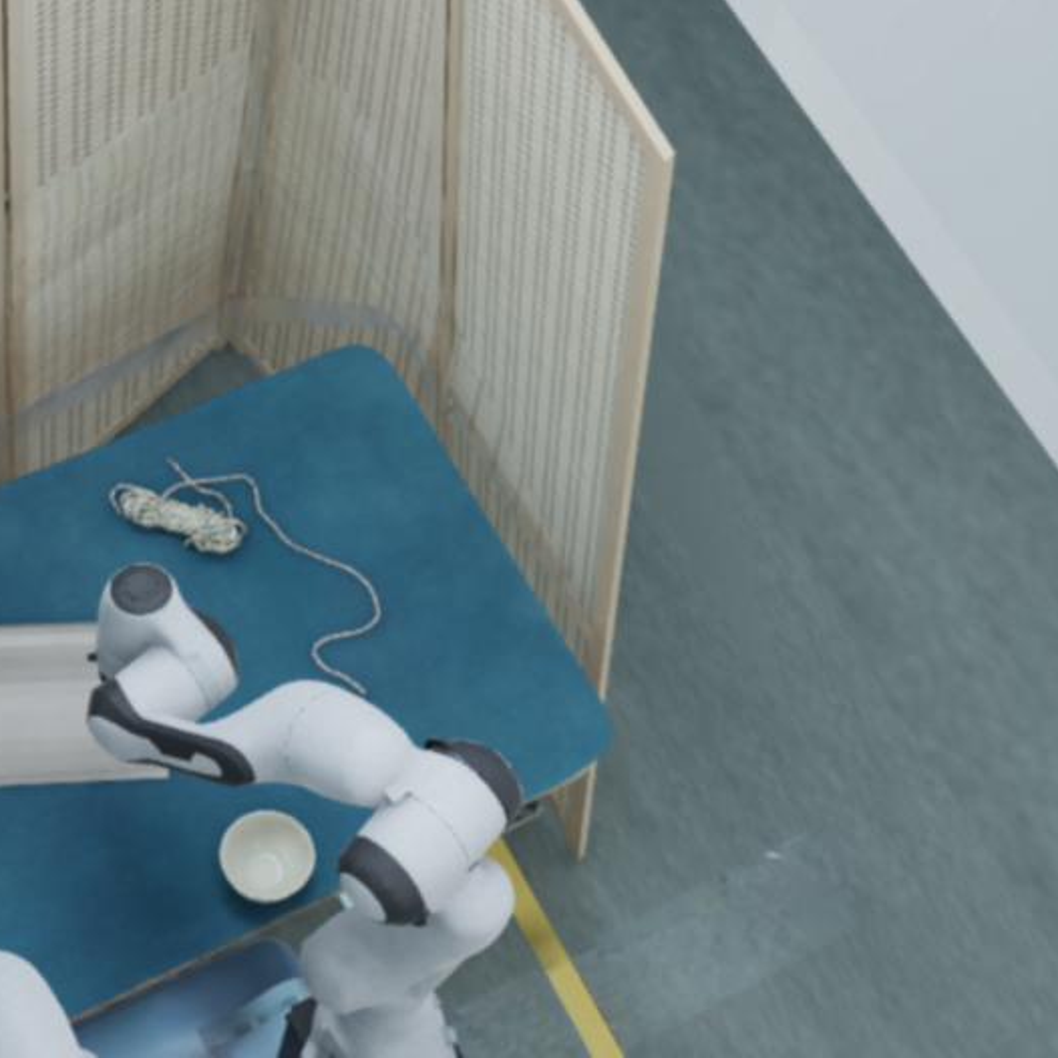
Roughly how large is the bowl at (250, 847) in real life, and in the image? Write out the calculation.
Actual size ≈ 12.2 cm
Edge pixels: (233, 888), (299, 822)
Size in pixels = √((299 − 233)² + (888 − 822)²) = 93 px
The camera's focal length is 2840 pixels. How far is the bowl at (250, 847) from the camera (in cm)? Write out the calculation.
Depth = focal length × actual size / size in pixels = 2840 × 12.2 / 93 = 372.6 cm
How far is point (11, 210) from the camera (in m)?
3.797
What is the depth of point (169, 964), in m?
3.530
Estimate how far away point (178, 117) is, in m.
4.051
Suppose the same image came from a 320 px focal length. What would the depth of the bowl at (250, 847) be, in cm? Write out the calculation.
Depth = focal length × actual size / size in pixels = 320 × 12.2 / 93 = 42.0 cm
